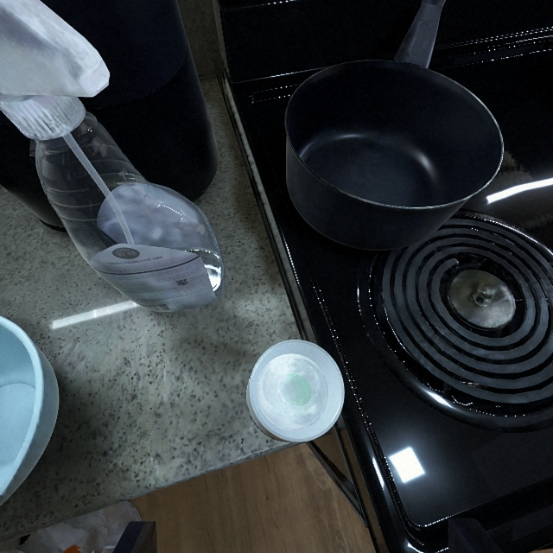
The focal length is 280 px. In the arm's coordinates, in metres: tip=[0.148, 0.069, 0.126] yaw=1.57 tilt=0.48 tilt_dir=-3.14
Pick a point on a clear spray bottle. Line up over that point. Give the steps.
Clear spray bottle: pixel (75, 174)
Going straight down, the gripper lands at: (284, 439)
Offset right in the image ≈ -0.119 m
Offset up in the image ≈ 0.147 m
Image right, in the arm's axes = (cos(yaw), sin(yaw)) = (cos(1.57), sin(1.57)) = (0.001, 1.000)
Image up, in the arm's axes = (-sin(yaw), cos(yaw)) = (-1.000, 0.001)
Move = offset right · image right + offset up · image up = -0.119 · (0.001, 1.000) + 0.147 · (-1.000, 0.001) = (-0.147, -0.119) m
Target = tip + move = (0.148, 0.069) + (-0.147, -0.119) = (0.001, -0.050) m
Distance to move = √((-0.147)² + (-0.119)²) = 0.189 m
Lined up before moving (within 0.02 m)? 0.189 ≥ 0.02, so no
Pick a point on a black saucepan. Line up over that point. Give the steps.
Black saucepan: pixel (350, 134)
Going straight down, the gripper lands at: (284, 439)
Offset right in the image ≈ 0.086 m
Offset up in the image ≈ 0.345 m
Image right, in the arm's axes = (cos(yaw), sin(yaw)) = (cos(1.57), sin(1.57)) = (0.001, 1.000)
Image up, in the arm's axes = (-sin(yaw), cos(yaw)) = (-1.000, 0.001)
Move = offset right · image right + offset up · image up = 0.086 · (0.001, 1.000) + 0.345 · (-1.000, 0.001) = (-0.345, 0.086) m
Target = tip + move = (0.148, 0.069) + (-0.345, 0.086) = (-0.197, 0.155) m
Distance to move = √((-0.345)² + 0.086²) = 0.356 m
Lined up before moving (within 0.02 m)? 0.356 ≥ 0.02, so no
